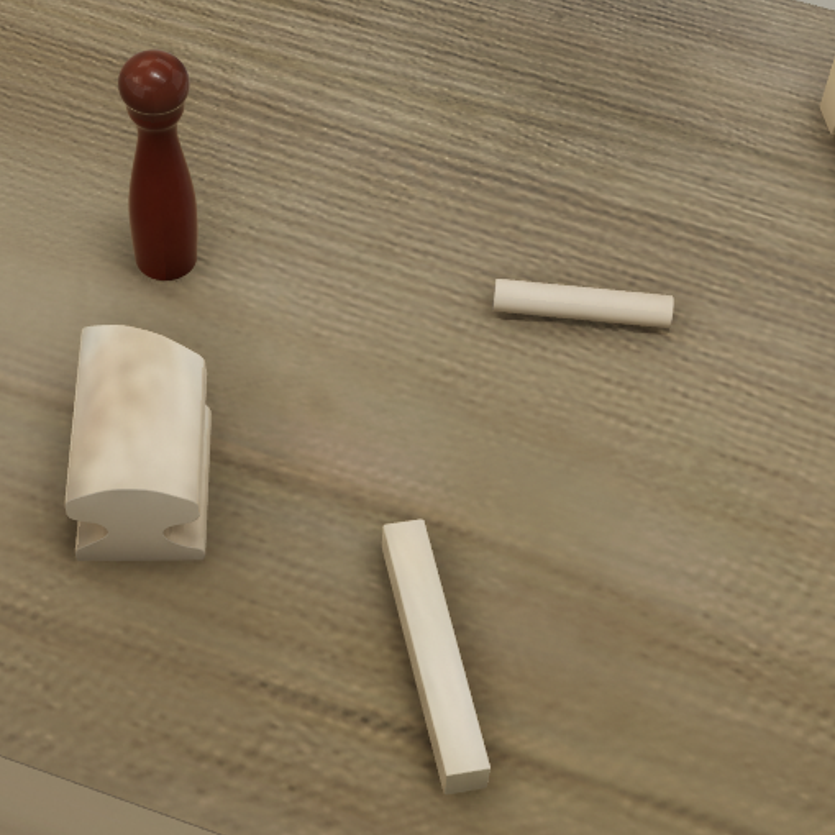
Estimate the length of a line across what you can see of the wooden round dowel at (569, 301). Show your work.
Actual size: about 4.8 cm
Endpoints: (494, 294), (672, 312)
Apparent size = sqrt((672 - 494)^2 + (312 - 294)^2) = 179 px
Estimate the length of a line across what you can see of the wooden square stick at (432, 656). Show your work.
Actual size: about 1.2 cm
Endpoints: (410, 662), (458, 650)
Apparent size = sqrt((458 - 410)^2 + (662 - 650)^2) = 49 px
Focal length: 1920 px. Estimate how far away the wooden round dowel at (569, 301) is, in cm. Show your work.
Distance = focal length * actual size / apparent size = 1920 * 4.8 / 179 = 51.5 cm
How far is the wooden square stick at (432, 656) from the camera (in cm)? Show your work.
Distance = focal length * actual size / apparent size = 1920 * 1.2 / 49 = 47.0 cm
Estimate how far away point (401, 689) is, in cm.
45.4
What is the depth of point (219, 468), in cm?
49.0
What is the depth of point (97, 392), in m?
0.467
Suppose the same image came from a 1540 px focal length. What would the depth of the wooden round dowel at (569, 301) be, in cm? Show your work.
Distance = focal length * actual size / apparent size = 1540 * 4.8 / 179 = 41.3 cm
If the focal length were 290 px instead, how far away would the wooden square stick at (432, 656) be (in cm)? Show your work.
Distance = focal length * actual size / apparent size = 290 * 1.2 / 49 = 7.1 cm
